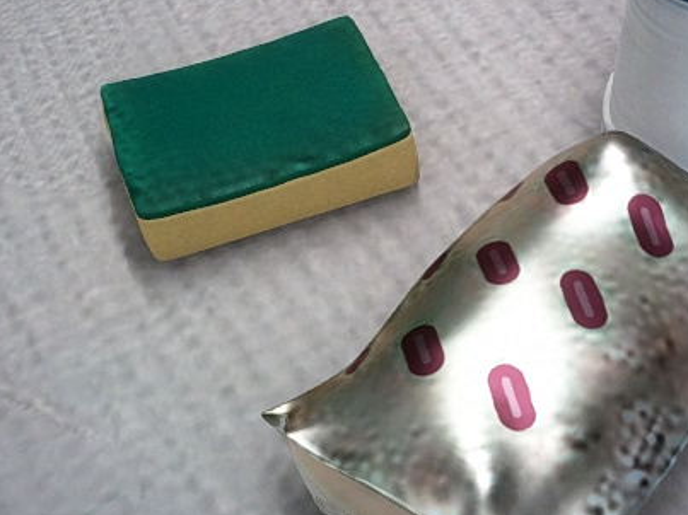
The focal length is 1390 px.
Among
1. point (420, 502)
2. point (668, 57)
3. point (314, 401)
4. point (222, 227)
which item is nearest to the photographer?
point (420, 502)

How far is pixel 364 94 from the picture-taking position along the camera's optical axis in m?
0.47

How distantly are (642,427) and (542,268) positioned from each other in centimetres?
5.3

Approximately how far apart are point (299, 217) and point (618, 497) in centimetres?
16.0

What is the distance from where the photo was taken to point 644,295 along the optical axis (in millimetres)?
395

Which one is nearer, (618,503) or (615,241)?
(618,503)

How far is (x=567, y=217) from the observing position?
1.345ft

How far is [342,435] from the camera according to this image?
380 mm

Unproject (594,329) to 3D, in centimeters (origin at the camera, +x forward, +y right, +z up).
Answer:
(38.5, 7.0, -2.0)

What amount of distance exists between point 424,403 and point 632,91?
14.5 cm

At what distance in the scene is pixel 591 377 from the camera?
14.88 inches

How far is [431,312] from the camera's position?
1.310 feet

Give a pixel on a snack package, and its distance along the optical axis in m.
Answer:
[487, 449], 0.364 m

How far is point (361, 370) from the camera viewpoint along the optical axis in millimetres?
396

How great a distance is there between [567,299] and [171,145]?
0.499 ft

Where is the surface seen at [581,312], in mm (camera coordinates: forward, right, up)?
(388, 66, -16)

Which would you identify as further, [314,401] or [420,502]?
[314,401]

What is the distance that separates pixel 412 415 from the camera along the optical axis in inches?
14.76
